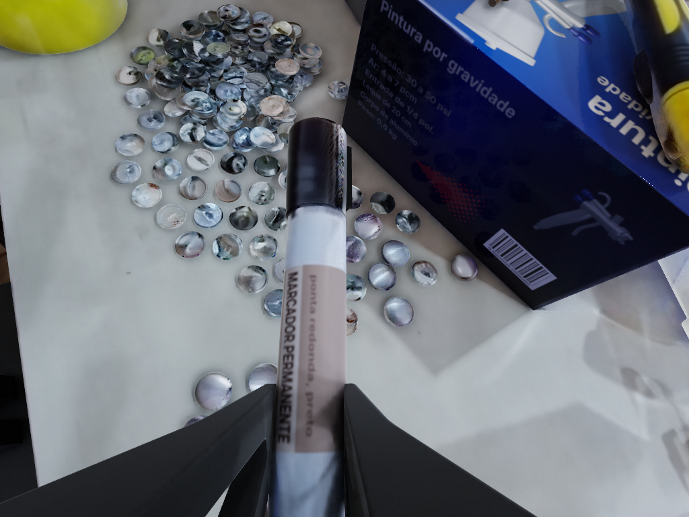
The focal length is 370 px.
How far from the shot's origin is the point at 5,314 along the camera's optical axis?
0.865 metres

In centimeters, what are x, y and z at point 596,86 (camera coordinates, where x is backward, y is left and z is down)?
(-19.0, -12.9, -8.8)

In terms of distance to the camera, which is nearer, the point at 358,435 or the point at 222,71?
the point at 358,435

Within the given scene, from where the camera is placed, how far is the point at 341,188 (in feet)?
0.379

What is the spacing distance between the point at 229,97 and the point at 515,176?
227 millimetres

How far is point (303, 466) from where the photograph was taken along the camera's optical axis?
8.4 centimetres

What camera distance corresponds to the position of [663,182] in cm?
17.0

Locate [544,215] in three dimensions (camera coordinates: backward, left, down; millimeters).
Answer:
(-219, -118, -26)

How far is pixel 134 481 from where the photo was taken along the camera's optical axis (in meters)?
0.043

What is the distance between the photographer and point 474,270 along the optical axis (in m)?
0.279

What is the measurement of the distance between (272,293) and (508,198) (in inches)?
6.49

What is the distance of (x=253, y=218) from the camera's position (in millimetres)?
273

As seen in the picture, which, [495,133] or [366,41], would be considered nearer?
[495,133]

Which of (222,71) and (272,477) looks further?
(222,71)

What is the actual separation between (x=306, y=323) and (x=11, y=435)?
0.999 metres

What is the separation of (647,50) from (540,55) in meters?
0.047

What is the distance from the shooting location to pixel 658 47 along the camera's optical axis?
6.71 inches

